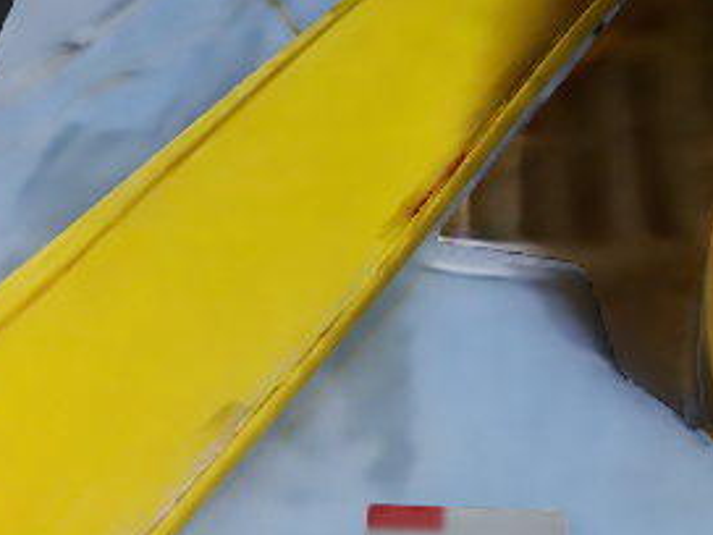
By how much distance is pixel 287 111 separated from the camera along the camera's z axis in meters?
0.224

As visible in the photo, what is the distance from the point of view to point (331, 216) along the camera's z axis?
0.670 ft

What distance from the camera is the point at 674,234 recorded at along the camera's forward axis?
0.660 feet

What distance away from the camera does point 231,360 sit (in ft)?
0.619

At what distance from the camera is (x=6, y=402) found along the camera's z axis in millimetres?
191

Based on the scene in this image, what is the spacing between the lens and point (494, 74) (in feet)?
0.716

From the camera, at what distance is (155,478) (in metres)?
0.177

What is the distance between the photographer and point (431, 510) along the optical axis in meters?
0.111
